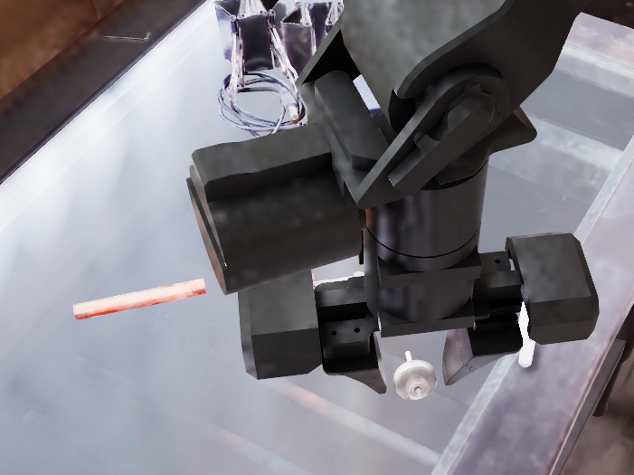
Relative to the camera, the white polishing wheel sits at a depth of 23.4in.
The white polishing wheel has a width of 1.0in.
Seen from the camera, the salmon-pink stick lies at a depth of 25.2in.
